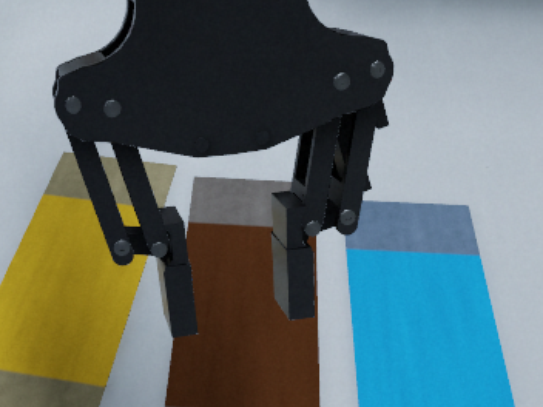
Along the camera's viewing axis, the surface at column 147, row 389 is 43 cm out.
Depth-wise, of the surface at column 400, row 273 and the surface at column 125, row 85, the nearer is the surface at column 125, row 85.
The depth of the surface at column 227, row 134 is 24 cm.
Between the surface at column 400, row 273 and the surface at column 14, row 80, the distance is 29 cm.
A string stretched from the surface at column 125, row 85 to the surface at column 233, row 247 would measure 28 cm.
From the viewpoint of this photo, the surface at column 372, row 349 is 46 cm away.
Along the camera's viewing axis, the surface at column 233, row 247 is 50 cm out.
